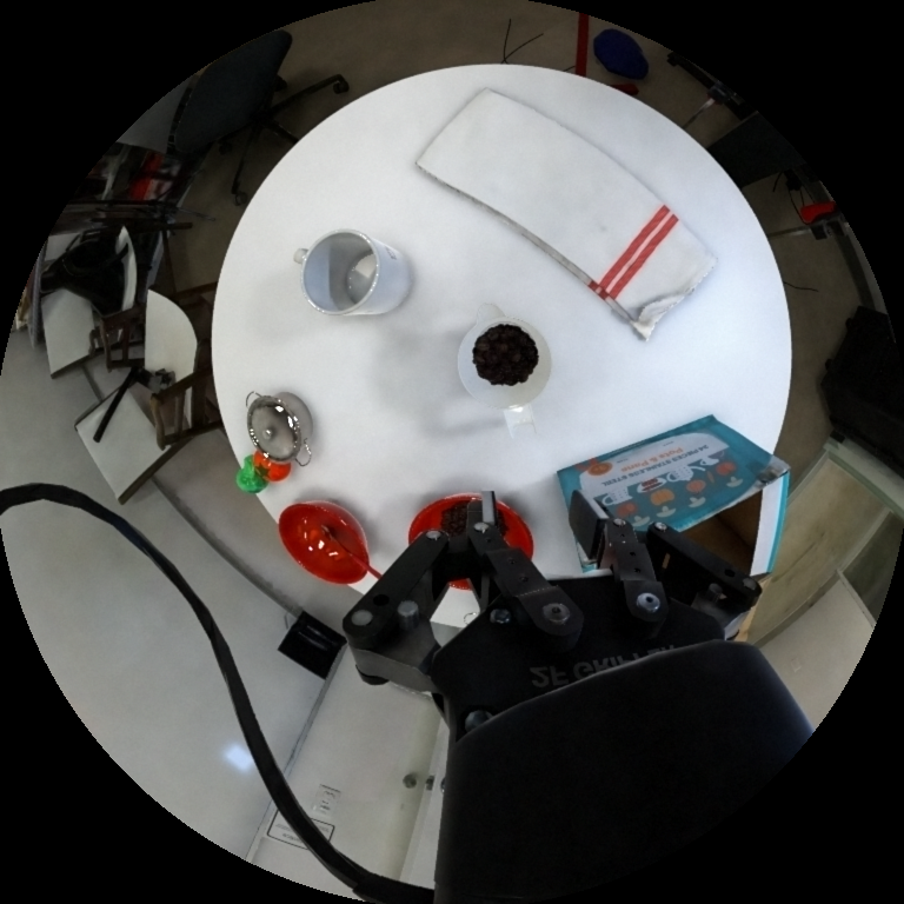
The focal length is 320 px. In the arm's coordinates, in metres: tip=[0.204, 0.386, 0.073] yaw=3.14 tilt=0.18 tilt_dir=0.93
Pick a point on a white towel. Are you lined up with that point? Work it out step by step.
White towel: at (590, 218)
Spot straight below the gripper: (522, 422)
Gap right in the picture ≈ 0.075 m
Gap up in the picture ≈ 0.213 m
Picture right, in the arm's axes = (cos(yaw), sin(yaw)) = (cos(3.14), sin(3.14)) = (-1.000, 0.002)
Picture up, in the arm's axes = (-sin(yaw), cos(yaw)) = (-0.002, -1.000)
Move = gap right × picture right + gap up × picture up = 0.075 × (-1.000, 0.002) + 0.213 × (-0.002, -1.000) = (-0.075, -0.213) m
Target = tip + move = (0.204, 0.386) + (-0.075, -0.213) = (0.129, 0.173) m
Length of the move = √((-0.075)² + (-0.213)²) = 0.226 m
Lined up (within 0.02 m)? 0.226 ≥ 0.02, so no
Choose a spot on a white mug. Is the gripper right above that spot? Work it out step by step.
White mug: at (343, 287)
Spot straight below the gripper: (522, 422)
Gap right in the picture ≈ -0.198 m
Gap up in the picture ≈ 0.139 m
Picture right, in the arm's axes = (cos(yaw), sin(yaw)) = (cos(3.14), sin(3.14)) = (-1.000, 0.002)
Picture up, in the arm's axes = (-sin(yaw), cos(yaw)) = (-0.002, -1.000)
Move = gap right × picture right + gap up × picture up = -0.198 × (-1.000, 0.002) + 0.139 × (-0.002, -1.000) = (0.198, -0.139) m
Target = tip + move = (0.204, 0.386) + (0.198, -0.139) = (0.402, 0.247) m
Length of the move = √(0.198² + (-0.139)²) = 0.242 m
Lined up (within 0.02 m)? 0.242 ≥ 0.02, so no
